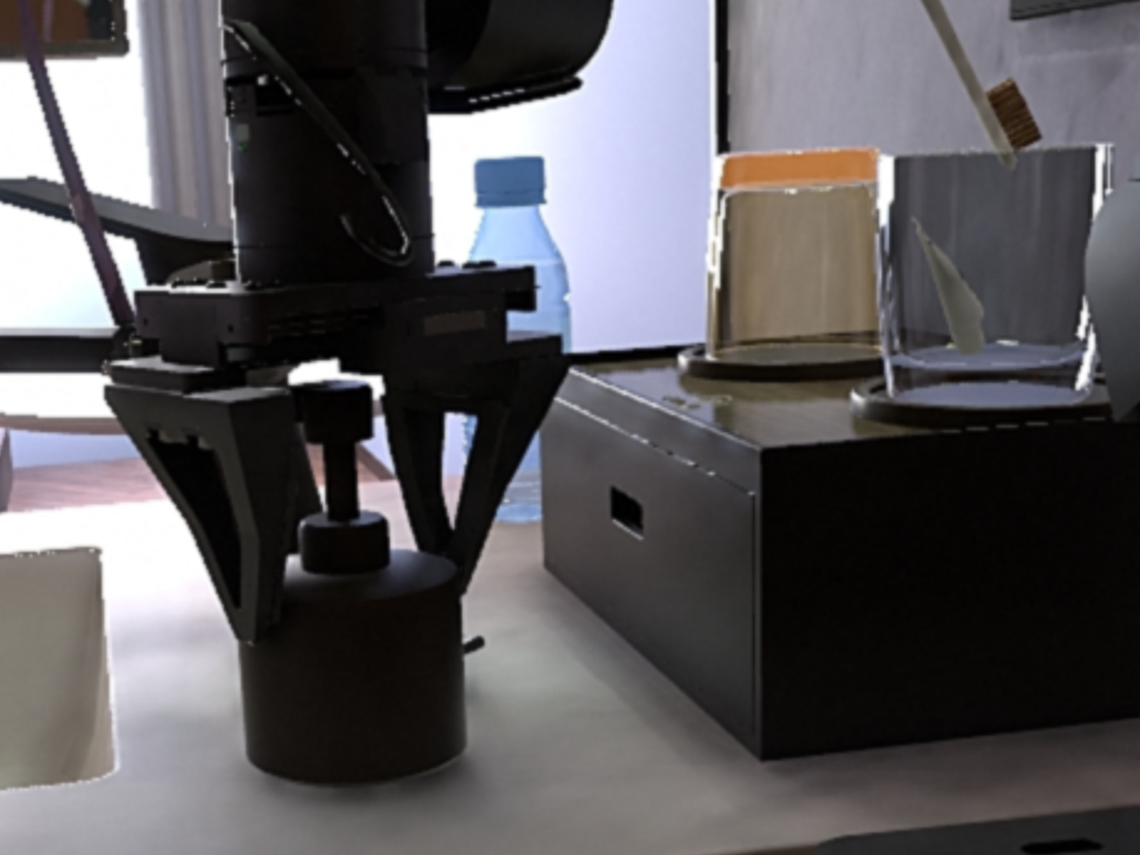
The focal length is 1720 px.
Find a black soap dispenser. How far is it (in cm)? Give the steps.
Position in the image: (383, 689)
Opposite edges: (241, 674), (463, 664)
Span in pixels = √((463 − 241)² + (674 − 664)²) = 222 px
Actual span ≈ 6.6 cm
Depth = focal length × actual span ÷ span in pixels = 1720 × 6.6 ÷ 222 = 51.1 cm
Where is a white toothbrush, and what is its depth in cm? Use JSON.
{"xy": [1007, 120], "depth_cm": 53.8}
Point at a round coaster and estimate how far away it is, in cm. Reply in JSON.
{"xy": [694, 364], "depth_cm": 67.7}
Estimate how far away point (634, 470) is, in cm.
61.0
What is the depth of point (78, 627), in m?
0.861
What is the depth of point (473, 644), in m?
0.583
